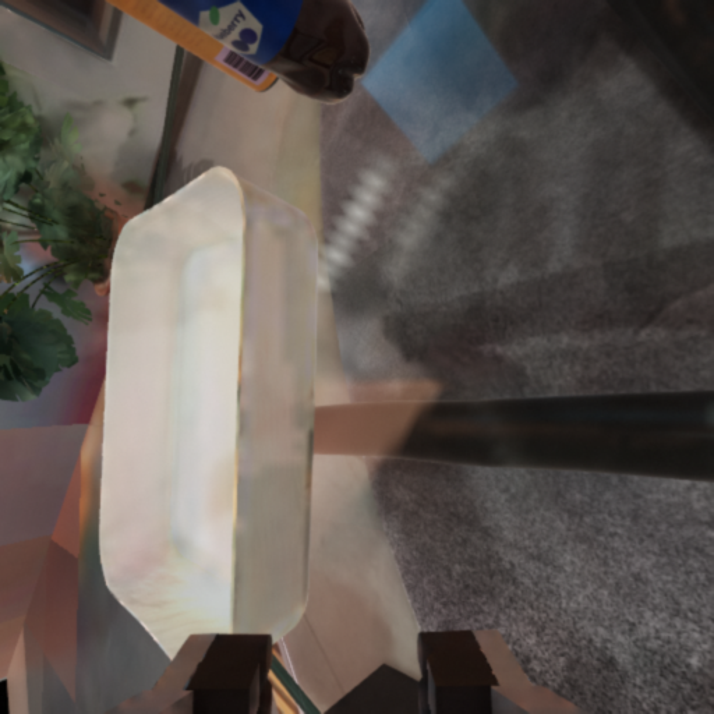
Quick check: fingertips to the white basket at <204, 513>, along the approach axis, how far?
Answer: approximately 34.9 centimeters
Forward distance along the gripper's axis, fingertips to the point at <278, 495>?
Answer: approximately 20.2 centimeters
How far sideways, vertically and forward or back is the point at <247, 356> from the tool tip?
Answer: 6.5 centimeters left, 7.6 centimeters up, 17.1 centimeters forward
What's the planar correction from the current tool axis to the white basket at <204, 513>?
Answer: 15.1 centimeters left, 6.8 centimeters down
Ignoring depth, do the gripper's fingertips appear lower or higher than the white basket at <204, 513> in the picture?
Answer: lower
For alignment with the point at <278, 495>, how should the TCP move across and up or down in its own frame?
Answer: 4.9 centimeters left, 1.6 centimeters down
